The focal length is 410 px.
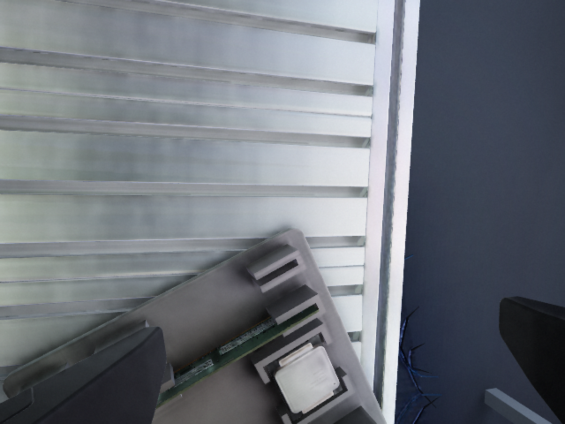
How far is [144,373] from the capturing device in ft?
0.294

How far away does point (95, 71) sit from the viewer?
26.1 centimetres

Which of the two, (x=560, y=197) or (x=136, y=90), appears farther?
(x=560, y=197)

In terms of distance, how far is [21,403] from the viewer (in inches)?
2.55

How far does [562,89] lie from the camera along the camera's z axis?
4.777ft

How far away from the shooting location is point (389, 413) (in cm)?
35.8

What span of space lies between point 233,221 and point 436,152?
1.174 meters

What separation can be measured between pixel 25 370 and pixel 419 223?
1.237 meters

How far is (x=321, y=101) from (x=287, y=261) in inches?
4.87

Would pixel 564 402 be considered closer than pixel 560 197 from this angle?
Yes

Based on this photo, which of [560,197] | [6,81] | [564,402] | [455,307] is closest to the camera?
[564,402]

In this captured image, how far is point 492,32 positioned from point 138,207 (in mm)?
1446

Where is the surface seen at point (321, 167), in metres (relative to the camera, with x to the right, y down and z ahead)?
(0.030, -0.034, 0.314)

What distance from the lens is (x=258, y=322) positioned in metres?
0.303

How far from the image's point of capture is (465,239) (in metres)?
1.396

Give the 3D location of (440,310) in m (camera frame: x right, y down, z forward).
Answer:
(0.541, 0.336, 1.396)

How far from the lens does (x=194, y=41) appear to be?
10.90 inches
